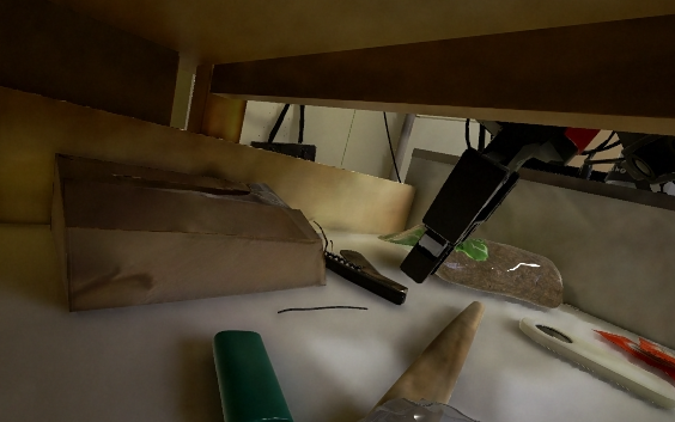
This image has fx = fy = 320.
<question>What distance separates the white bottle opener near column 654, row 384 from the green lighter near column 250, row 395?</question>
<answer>0.283 m</answer>
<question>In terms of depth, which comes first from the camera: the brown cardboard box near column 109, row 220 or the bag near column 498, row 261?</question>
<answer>the brown cardboard box</answer>
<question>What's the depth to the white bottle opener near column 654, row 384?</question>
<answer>0.221 m</answer>
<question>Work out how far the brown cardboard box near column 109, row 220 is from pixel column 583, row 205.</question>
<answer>0.488 m</answer>
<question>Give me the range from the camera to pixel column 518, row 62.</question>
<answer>0.116 m</answer>
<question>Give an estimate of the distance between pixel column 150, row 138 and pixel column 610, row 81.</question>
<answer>0.308 m</answer>
